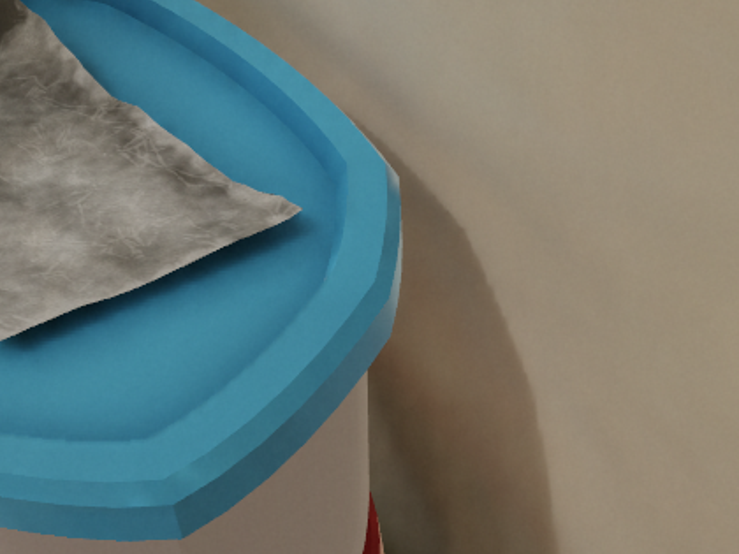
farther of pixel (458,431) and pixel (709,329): pixel (458,431)
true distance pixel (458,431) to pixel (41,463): 13.6 cm
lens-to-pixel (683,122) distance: 22.0 cm
